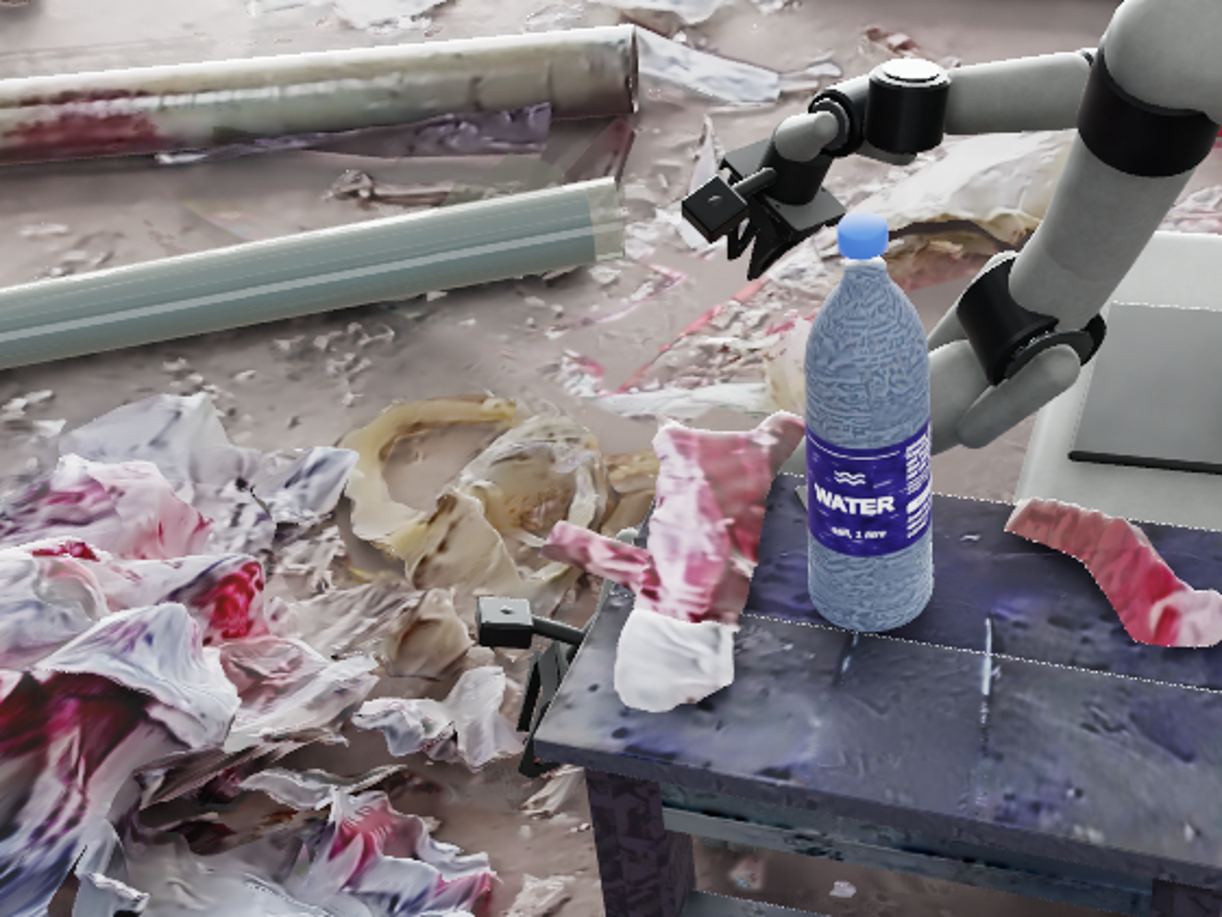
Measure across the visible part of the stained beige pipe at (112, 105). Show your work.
True span: about 9.3 cm
Opposite edges: (109, 72), (117, 156)
Span in the image = sqrt((117 - 109)^2 + (156 - 72)^2) = 84 px
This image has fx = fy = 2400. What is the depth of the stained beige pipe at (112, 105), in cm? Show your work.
Depth = focal length * true span / span in the image = 2400 * 9.3 / 84 = 265.7 cm
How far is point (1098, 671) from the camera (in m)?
1.496
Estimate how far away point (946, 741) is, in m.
1.467
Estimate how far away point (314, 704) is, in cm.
197.3
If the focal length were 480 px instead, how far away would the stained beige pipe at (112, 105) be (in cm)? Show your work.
Depth = focal length * true span / span in the image = 480 * 9.3 / 84 = 53.1 cm
